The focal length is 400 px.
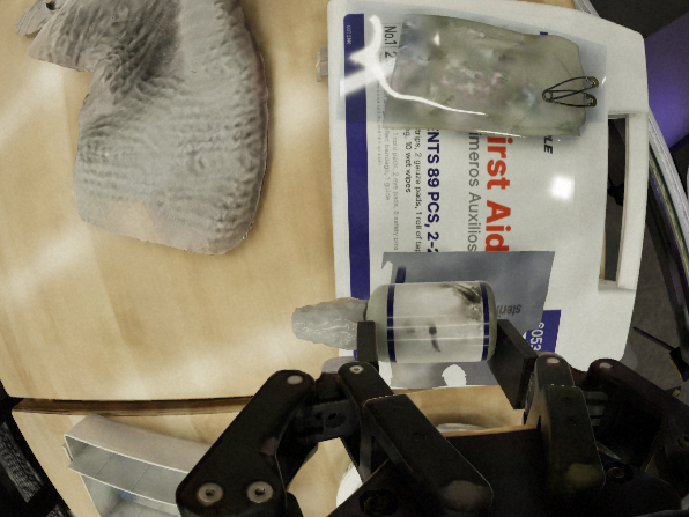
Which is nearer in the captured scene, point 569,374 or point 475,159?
point 569,374

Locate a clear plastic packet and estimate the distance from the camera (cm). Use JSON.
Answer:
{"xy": [509, 74], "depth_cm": 17.2}

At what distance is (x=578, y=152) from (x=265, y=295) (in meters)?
0.207

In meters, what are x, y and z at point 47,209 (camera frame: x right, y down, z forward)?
(-0.240, -0.040, 0.257)

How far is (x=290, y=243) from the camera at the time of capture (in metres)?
0.242

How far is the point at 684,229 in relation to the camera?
0.365m

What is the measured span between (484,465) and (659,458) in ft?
0.168

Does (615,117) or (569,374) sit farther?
(615,117)

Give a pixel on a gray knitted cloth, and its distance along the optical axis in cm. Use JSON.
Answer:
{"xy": [158, 10], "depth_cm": 18.1}

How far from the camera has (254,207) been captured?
0.234 meters

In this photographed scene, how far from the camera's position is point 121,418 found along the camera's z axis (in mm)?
298

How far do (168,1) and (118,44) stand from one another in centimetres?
4.7

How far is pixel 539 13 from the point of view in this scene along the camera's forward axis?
16.8cm

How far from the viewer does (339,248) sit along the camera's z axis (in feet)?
0.691

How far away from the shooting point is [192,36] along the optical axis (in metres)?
0.190

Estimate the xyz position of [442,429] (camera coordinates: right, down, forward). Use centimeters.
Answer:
(6.4, 11.4, 24.1)

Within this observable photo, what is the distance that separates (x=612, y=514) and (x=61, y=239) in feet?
1.163

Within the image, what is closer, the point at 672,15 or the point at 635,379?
the point at 635,379

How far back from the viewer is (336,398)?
0.111 meters
